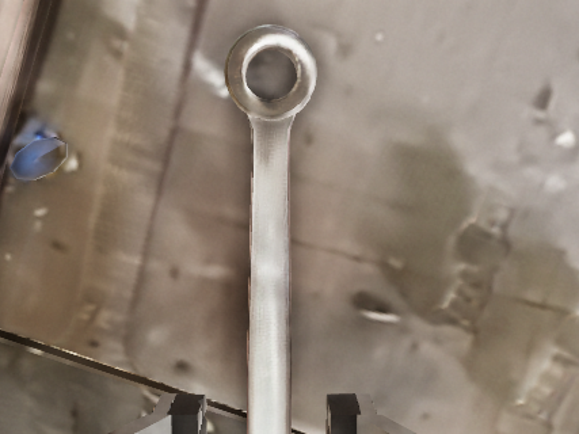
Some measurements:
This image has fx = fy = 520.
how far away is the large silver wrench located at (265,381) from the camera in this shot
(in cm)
19.2cm

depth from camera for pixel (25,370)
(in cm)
19.7cm

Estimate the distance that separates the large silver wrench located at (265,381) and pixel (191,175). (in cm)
8.1cm

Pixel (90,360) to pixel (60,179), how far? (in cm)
7.2cm

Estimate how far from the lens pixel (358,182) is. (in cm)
19.0cm

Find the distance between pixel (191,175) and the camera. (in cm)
18.9cm

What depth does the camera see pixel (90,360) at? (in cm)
20.4cm

